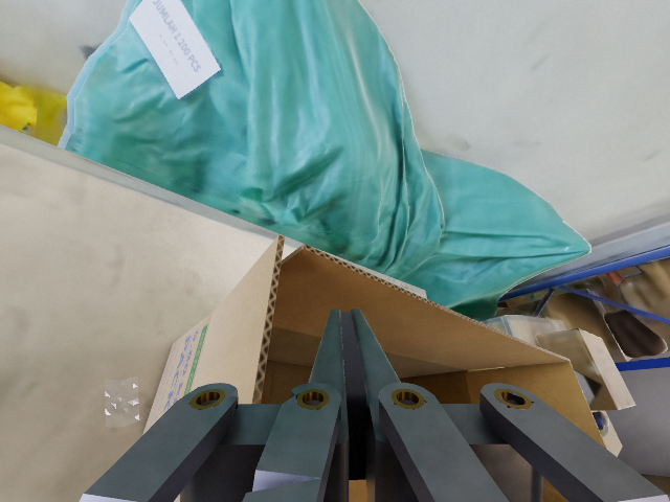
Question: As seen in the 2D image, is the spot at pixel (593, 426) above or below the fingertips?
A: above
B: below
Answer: B

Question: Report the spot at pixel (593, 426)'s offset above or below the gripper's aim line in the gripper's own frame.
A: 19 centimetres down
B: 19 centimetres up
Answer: A

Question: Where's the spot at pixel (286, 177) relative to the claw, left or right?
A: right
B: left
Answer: B

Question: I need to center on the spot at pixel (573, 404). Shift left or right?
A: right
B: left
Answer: A

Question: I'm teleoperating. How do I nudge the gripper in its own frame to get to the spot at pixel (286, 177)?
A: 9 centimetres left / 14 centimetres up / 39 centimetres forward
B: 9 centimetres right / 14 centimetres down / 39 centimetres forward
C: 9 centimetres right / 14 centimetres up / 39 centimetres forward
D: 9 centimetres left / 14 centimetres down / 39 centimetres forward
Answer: A

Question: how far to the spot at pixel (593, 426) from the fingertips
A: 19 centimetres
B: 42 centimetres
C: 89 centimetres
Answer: B

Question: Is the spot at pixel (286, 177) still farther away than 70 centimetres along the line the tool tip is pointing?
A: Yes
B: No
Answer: B

